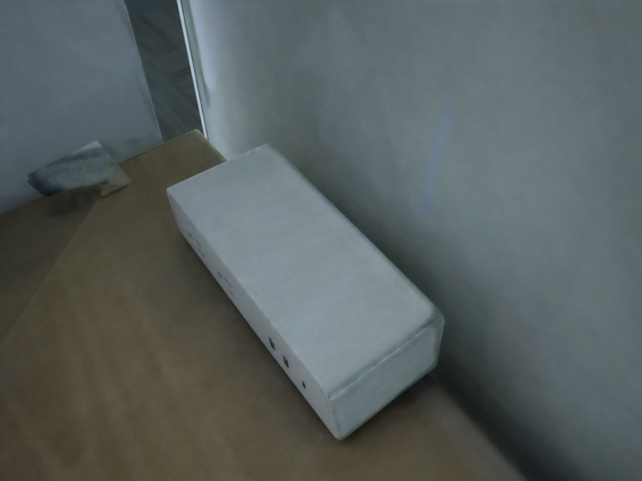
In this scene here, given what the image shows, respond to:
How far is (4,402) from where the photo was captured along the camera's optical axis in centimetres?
28.4

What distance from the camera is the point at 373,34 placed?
238 millimetres

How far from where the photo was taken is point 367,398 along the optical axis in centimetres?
25.9

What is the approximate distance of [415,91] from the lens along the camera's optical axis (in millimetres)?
234

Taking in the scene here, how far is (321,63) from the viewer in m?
0.284

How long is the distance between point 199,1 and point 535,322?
326mm

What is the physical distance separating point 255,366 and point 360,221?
0.390 feet

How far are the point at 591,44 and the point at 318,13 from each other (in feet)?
0.492

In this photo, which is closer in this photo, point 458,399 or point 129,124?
point 458,399

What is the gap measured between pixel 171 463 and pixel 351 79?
23.1 cm

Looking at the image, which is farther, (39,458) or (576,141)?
(39,458)

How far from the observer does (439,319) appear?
26.5cm

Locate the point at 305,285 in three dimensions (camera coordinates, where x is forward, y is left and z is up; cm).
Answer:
(27.1, 0.9, -2.5)

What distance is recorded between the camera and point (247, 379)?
29.6 centimetres

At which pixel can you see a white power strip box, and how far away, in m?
(325, 285), 0.271 m

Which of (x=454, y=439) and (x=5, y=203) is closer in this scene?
(x=454, y=439)

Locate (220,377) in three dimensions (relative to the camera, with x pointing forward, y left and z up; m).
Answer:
(0.296, 0.061, -0.083)

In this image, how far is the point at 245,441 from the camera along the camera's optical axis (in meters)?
0.274
